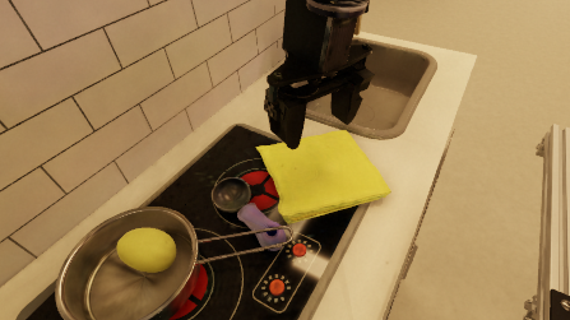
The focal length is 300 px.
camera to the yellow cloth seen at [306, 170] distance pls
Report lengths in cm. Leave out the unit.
31.9
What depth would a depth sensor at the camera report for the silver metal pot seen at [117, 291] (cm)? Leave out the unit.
24.4
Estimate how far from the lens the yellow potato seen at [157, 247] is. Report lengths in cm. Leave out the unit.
23.6
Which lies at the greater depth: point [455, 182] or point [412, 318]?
point [455, 182]
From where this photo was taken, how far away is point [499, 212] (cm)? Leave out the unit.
106.1
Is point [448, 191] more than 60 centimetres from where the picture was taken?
Yes
